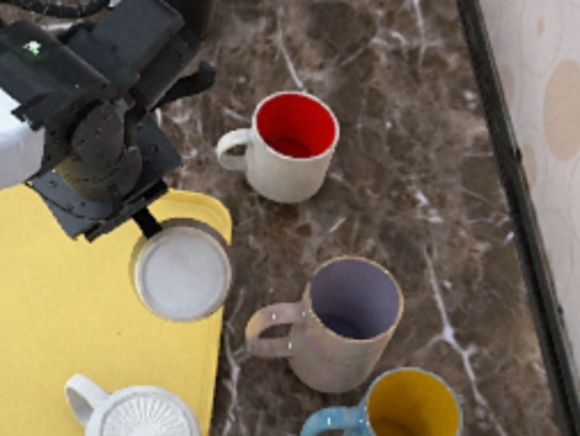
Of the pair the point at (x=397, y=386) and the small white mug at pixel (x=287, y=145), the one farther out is the small white mug at pixel (x=287, y=145).
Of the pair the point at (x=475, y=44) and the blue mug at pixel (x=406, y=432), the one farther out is the point at (x=475, y=44).
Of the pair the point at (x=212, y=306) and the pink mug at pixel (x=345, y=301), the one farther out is the pink mug at pixel (x=345, y=301).
